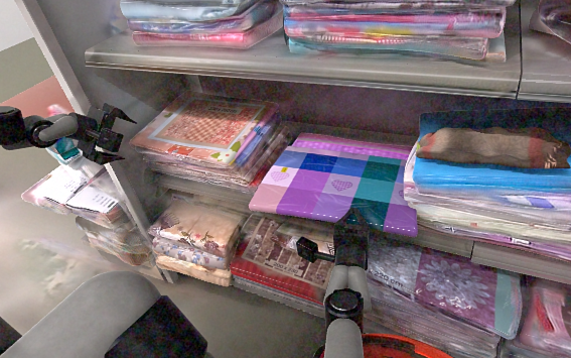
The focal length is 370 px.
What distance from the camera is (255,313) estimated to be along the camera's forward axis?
48.29 inches

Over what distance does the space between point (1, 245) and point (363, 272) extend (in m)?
1.69

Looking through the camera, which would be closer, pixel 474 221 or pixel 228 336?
pixel 474 221

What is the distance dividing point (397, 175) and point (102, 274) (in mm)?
714

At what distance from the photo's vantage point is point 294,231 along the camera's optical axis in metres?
1.12

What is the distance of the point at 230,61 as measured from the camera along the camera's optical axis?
2.478ft

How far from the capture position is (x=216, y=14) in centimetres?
74.1

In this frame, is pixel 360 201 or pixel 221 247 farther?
pixel 221 247

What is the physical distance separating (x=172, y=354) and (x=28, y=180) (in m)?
2.15

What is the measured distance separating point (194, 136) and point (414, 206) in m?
0.61

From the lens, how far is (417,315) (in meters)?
0.92

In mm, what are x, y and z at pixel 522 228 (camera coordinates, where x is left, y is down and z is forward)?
(-458, 95, 721)

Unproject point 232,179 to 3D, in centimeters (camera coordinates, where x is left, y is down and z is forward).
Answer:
(14.3, 0.0, 100.9)

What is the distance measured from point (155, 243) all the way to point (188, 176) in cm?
28.1

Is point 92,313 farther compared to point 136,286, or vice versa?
point 136,286

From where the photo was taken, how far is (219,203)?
3.984ft

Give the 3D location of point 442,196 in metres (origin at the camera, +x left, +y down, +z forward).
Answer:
(-0.321, 0.035, 0.762)

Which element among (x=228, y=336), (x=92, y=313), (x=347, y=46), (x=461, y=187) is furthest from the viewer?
(x=228, y=336)

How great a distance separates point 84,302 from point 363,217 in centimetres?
59.6

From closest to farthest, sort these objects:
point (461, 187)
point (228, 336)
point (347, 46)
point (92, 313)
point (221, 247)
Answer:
point (92, 313)
point (347, 46)
point (461, 187)
point (221, 247)
point (228, 336)

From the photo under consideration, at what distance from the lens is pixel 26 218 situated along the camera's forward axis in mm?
1769

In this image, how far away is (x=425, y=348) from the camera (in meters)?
0.75

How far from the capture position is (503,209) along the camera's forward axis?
0.73 m
